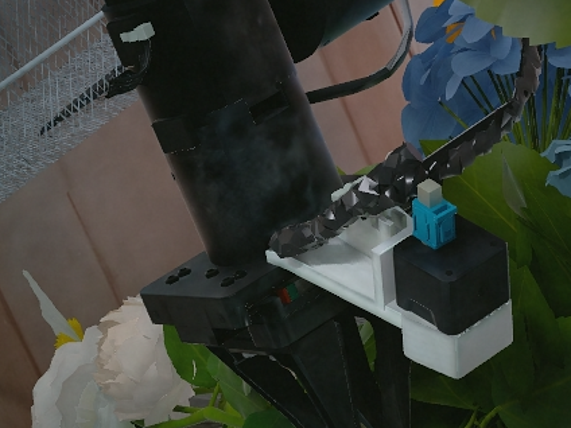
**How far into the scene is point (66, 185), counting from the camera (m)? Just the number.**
1.491

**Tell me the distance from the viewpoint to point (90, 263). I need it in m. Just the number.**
1.497

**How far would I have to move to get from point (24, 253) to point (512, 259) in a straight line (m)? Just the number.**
0.386

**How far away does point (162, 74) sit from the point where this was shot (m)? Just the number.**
1.036

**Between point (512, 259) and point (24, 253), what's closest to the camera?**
point (512, 259)

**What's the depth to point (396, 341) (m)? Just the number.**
1.079

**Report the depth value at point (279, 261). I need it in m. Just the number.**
1.038

